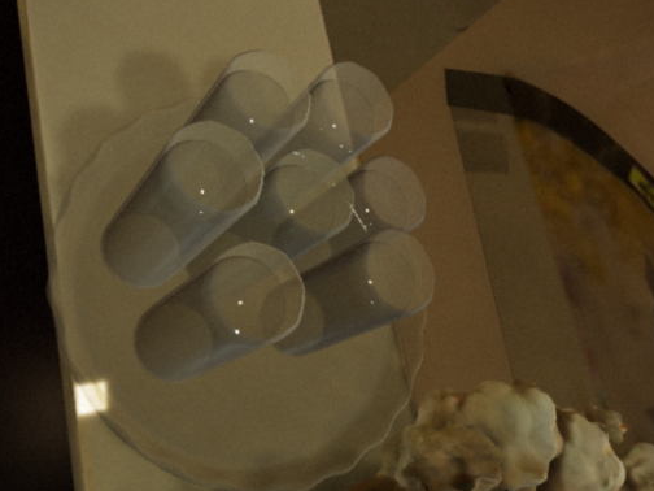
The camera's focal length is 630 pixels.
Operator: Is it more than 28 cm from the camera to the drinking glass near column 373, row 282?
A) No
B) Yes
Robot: B) Yes
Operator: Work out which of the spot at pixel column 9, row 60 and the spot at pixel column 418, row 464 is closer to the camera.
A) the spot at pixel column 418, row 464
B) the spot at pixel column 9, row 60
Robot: A) the spot at pixel column 418, row 464
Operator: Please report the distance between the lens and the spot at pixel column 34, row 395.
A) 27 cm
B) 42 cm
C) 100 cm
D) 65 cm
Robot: D) 65 cm
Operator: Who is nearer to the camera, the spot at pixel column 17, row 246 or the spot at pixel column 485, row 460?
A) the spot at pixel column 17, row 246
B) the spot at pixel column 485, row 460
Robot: B) the spot at pixel column 485, row 460
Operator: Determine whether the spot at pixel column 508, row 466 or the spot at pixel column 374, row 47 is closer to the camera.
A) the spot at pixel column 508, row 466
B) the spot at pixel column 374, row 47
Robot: A) the spot at pixel column 508, row 466
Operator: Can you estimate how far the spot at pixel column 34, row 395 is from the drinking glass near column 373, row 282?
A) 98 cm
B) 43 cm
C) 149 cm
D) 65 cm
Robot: B) 43 cm
